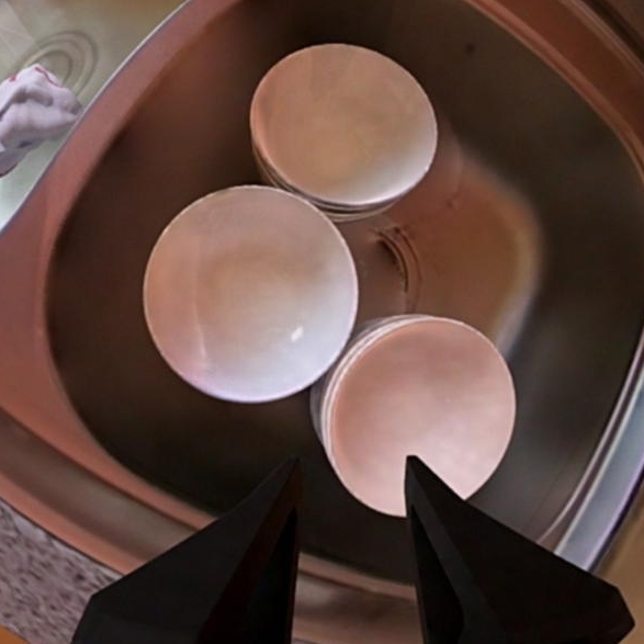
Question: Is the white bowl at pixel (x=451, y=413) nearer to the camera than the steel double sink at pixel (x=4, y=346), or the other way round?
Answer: Closer: the steel double sink

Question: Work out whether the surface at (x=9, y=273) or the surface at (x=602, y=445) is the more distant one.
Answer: That's the surface at (x=602, y=445).

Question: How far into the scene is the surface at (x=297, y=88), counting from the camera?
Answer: Depth: 243 mm.

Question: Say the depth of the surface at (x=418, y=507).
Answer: About 85 mm from the camera.

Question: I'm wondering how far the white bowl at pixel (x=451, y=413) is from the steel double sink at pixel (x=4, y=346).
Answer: Around 266 mm.

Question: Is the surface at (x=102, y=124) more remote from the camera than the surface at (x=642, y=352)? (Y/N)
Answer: N

